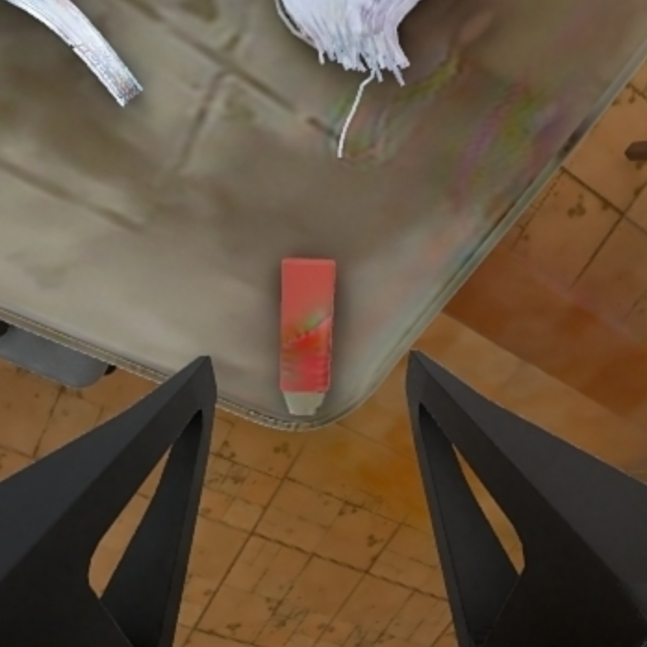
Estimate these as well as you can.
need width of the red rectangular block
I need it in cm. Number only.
2.4
